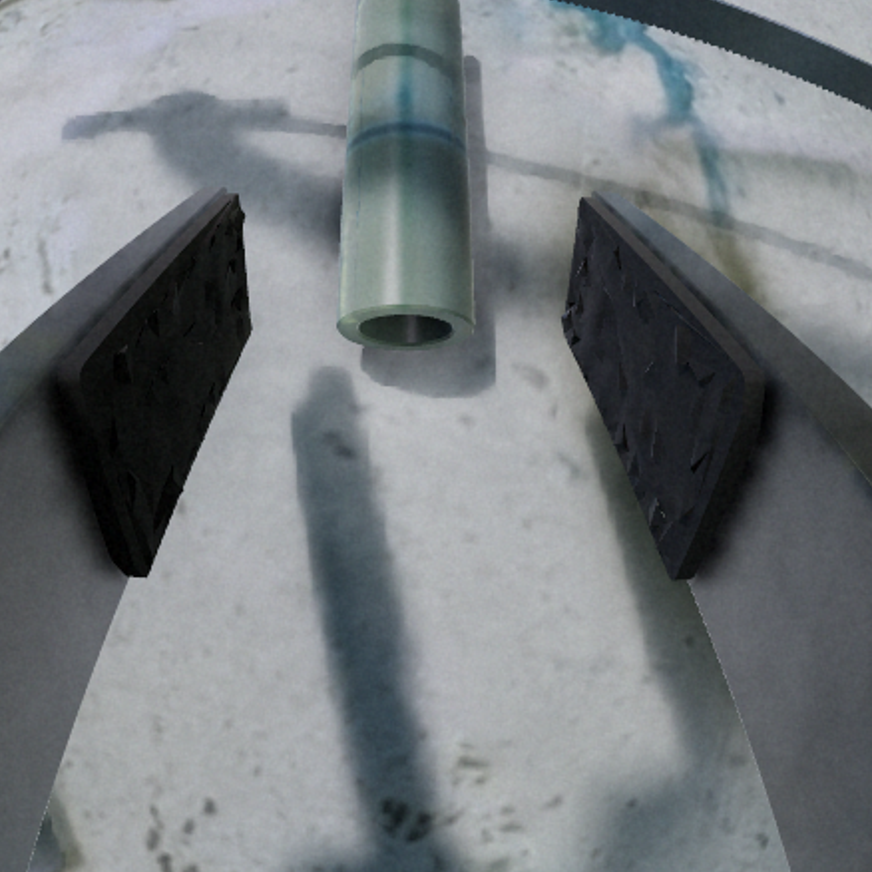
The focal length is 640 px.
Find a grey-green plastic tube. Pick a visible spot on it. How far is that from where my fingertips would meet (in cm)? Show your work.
Where the fingertips would meet: at (409, 262), depth ≈ 9.1 cm
Grey-green plastic tube: at (393, 124), depth ≈ 10.8 cm
Ahead = object depth - fingertip depth = 10.8 - 9.1 = 1.7 cm
Right of the fingertips ≈ -0.3 cm
Down from the fingertips ≈ -2.9 cm
Distance = sqrt(ahead^2 + right^2 + down^2) = sqrt(1.7^2 + (-0.3)^2 + (-2.9)^2) = 3.4 cm
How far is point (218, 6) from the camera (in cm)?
14.5
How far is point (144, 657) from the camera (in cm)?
11.0
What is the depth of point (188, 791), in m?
0.104
